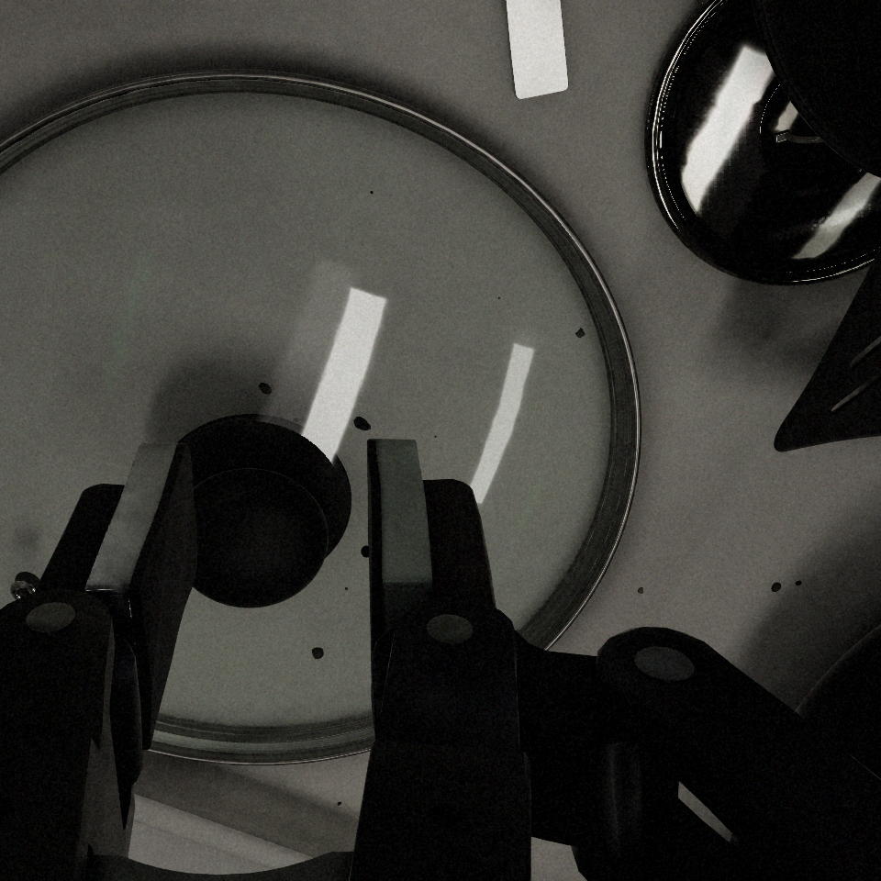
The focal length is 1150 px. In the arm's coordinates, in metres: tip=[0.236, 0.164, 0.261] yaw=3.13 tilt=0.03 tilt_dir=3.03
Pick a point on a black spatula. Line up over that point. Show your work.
Black spatula: pixel (860, 331)
Going straight down, the gripper lands at: (300, 163)
Gap right in the image: about 0.150 m
Gap up in the image: about -0.038 m
Image right, in the arm's axes = (cos(yaw), sin(yaw)) = (cos(3.13), sin(3.13)) = (-1.000, 0.012)
Image up, in the arm's axes = (-sin(yaw), cos(yaw)) = (-0.012, -1.000)
Move = gap right * image right + gap up * image up = 0.150 * (-1.000, 0.012) + (-0.038) * (-0.012, -1.000) = (-0.150, 0.040) m
Goal = tip + move = (0.236, 0.164) + (-0.150, 0.040) = (0.086, 0.204) m
Length of the move = sqrt((-0.150)^2 + 0.040^2) = 0.155 m
Lined up to begin with (within 0.02 m)? 0.155 >= 0.02, so no
